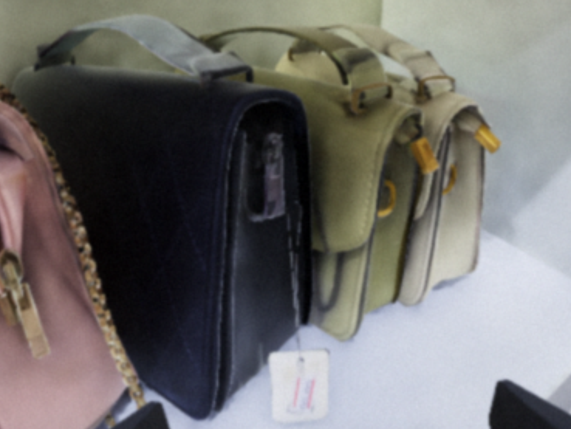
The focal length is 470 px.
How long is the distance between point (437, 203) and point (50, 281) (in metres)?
0.211

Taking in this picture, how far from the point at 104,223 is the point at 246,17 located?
0.241 m

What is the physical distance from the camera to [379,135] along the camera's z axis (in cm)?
21.5

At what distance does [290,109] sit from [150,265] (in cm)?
9.7

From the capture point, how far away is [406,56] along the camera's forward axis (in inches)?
9.93

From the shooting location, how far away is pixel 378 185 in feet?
0.727

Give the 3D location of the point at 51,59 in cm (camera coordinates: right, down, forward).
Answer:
(-15.7, -10.4, 27.6)

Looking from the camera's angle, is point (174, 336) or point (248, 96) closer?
point (248, 96)

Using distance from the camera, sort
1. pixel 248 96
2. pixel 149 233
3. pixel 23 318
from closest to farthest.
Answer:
pixel 23 318
pixel 248 96
pixel 149 233

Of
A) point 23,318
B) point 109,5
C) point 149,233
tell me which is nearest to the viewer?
point 23,318

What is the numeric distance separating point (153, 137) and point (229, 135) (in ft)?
0.129

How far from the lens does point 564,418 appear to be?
0.072 m

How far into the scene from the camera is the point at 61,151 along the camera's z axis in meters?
0.241

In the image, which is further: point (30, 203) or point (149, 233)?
point (149, 233)

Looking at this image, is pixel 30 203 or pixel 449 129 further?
pixel 449 129

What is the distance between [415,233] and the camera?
0.291 meters

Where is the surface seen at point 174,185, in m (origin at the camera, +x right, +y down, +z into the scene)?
(-0.046, -0.012, 0.190)

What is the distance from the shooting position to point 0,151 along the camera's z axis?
152 millimetres

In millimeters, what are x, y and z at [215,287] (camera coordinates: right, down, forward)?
(-30, 31, 196)

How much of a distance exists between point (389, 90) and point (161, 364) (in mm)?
186

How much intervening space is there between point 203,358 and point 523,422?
158mm

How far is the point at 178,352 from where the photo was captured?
8.63 inches

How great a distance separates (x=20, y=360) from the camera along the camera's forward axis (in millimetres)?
161
